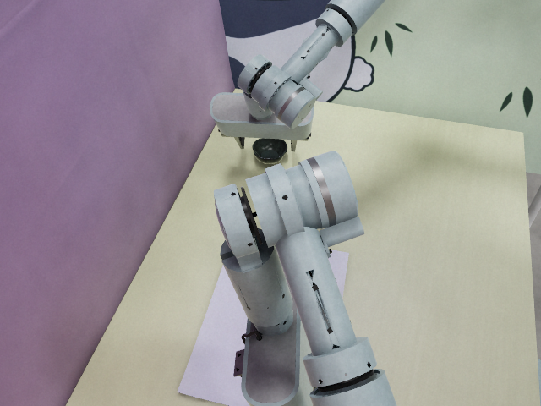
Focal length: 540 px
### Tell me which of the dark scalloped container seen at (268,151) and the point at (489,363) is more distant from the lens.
the dark scalloped container seen at (268,151)

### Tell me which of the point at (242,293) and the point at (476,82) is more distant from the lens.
the point at (476,82)

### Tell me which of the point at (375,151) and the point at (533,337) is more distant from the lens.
the point at (375,151)

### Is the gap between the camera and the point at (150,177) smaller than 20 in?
nope

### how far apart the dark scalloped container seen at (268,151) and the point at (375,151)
approximately 8.1 in

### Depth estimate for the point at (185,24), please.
approximately 35.9 in

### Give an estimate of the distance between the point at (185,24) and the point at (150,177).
approximately 10.7 in

